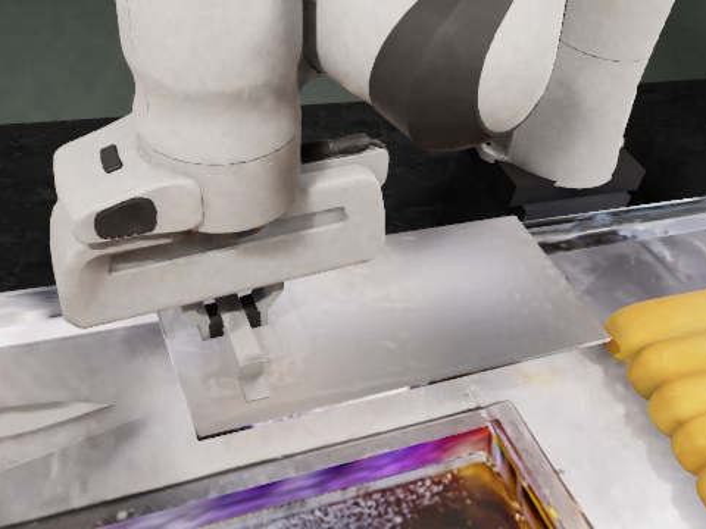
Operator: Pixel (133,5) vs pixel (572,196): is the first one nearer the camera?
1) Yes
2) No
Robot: 1)
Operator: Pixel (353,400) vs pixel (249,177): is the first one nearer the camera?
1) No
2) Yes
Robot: 1)
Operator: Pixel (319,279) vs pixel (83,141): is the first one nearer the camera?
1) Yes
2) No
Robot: 2)
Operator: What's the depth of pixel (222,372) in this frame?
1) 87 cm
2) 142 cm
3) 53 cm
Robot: 3)
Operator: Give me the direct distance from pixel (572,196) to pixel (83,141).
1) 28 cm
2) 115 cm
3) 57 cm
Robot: 3)
